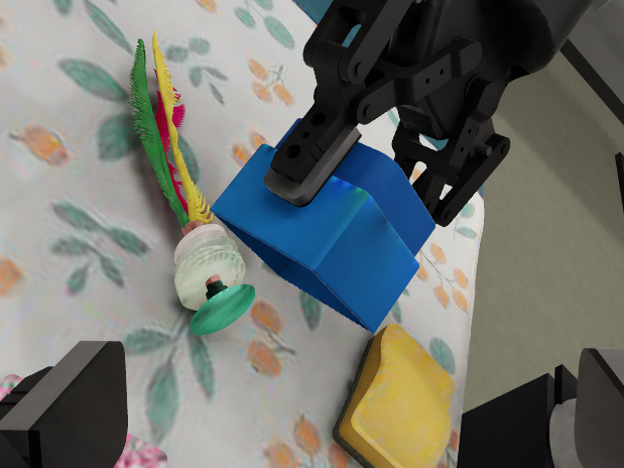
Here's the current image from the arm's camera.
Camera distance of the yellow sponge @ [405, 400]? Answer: 48 centimetres
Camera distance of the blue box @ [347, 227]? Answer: 28 centimetres
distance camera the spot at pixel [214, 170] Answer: 51 centimetres
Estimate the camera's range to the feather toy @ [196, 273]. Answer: 42 centimetres
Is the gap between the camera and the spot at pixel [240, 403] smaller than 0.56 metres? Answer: Yes
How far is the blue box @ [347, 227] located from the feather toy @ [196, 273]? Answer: 16 centimetres
